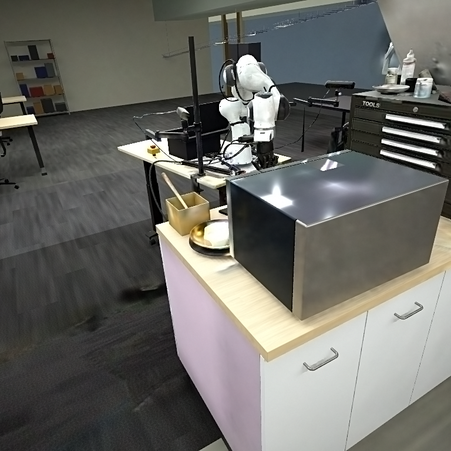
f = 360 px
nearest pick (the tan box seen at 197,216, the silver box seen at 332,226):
The silver box.
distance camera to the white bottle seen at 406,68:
1.60 meters.
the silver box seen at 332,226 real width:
0.63 meters.
